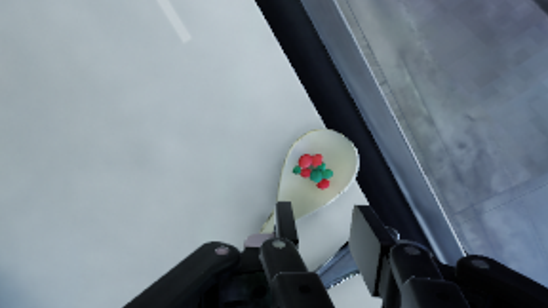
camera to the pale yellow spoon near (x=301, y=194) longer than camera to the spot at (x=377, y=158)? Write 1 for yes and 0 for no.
0
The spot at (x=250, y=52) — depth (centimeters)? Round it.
Looks like 18 cm.
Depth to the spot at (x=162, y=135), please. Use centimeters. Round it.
I'd estimate 19 cm.
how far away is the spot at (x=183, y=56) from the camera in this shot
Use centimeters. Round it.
Roughly 18 cm from the viewpoint.
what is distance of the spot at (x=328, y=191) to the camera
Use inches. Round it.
Estimated at 8 in.
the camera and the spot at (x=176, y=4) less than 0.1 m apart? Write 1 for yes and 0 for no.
0
